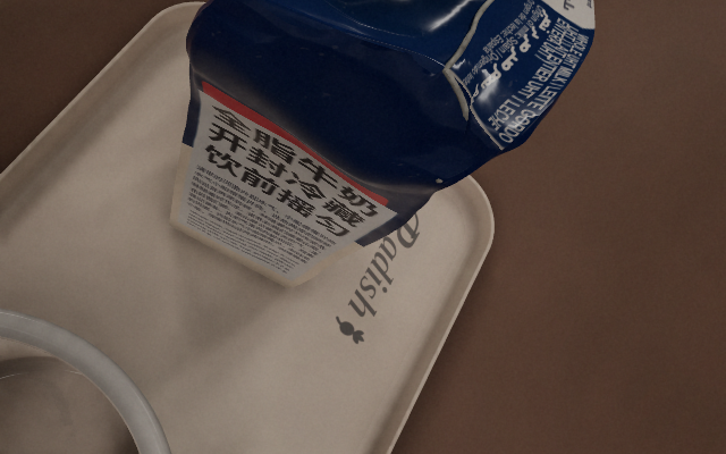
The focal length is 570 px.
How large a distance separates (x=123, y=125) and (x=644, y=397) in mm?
334

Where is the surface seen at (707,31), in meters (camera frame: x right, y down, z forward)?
(0.276, -0.157, 0.457)

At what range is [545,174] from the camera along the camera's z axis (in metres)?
0.368

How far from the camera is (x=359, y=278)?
307 mm

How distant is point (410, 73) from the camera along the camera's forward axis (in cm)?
11.5

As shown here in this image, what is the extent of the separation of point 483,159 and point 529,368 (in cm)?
23.6

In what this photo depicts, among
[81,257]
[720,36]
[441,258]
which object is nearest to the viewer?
[81,257]

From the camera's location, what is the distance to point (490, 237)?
0.323 meters

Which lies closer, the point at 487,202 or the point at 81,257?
the point at 81,257

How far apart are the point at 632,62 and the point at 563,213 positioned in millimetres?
145

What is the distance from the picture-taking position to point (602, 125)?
39.5 centimetres

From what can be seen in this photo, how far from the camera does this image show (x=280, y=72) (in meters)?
0.124

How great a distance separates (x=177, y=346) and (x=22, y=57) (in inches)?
6.56

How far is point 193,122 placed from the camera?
17.5 centimetres

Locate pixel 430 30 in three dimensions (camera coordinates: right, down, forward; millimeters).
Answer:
(14, -40, 116)

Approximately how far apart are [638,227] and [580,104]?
0.301 ft

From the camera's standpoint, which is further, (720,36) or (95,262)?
(720,36)

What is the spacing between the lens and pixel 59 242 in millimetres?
267

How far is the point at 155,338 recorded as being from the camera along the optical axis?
0.879ft

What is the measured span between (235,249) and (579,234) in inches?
8.59

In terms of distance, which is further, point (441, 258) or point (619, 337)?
point (619, 337)

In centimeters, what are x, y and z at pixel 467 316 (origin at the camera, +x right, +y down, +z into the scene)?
(5.9, 5.0, 32.3)

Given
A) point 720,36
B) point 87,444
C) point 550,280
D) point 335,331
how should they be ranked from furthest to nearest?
point 720,36
point 550,280
point 335,331
point 87,444
